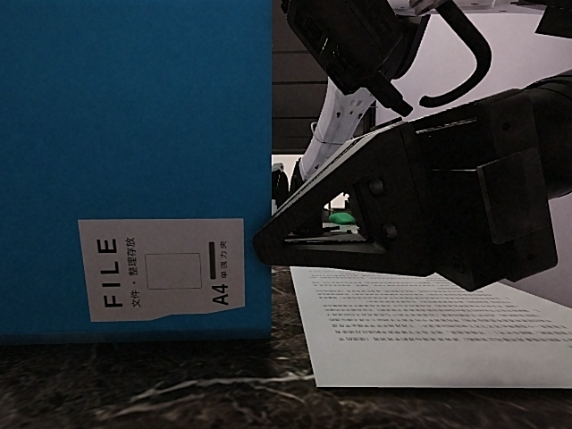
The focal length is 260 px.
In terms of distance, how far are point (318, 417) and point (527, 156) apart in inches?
4.62

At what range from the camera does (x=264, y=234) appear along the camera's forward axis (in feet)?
0.424

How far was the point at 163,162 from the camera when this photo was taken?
12.4cm

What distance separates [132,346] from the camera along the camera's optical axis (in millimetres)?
149

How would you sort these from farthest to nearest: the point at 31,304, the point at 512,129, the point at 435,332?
the point at 435,332, the point at 31,304, the point at 512,129

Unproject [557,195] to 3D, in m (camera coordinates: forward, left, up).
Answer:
(0.127, -0.123, 0.009)

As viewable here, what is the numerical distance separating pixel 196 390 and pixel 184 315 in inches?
1.43

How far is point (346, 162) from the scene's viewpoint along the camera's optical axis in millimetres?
115

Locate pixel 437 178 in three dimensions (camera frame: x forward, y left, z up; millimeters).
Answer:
(107, -59, 14)

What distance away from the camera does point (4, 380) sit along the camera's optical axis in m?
0.117

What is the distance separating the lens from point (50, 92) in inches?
4.47

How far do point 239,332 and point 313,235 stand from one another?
39.9 cm

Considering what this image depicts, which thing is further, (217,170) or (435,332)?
(435,332)

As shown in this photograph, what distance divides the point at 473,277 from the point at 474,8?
0.198 metres

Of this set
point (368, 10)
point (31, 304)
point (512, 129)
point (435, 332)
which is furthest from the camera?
point (435, 332)

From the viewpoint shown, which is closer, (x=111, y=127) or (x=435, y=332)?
(x=111, y=127)

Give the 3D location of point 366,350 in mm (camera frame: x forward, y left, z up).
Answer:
(147, -44, -75)

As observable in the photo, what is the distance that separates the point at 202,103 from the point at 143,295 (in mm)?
102

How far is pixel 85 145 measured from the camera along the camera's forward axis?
0.119 meters

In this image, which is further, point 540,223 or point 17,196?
point 17,196

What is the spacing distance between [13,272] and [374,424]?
18.0 centimetres

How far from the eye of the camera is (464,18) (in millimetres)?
101

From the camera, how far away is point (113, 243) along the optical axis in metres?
0.128
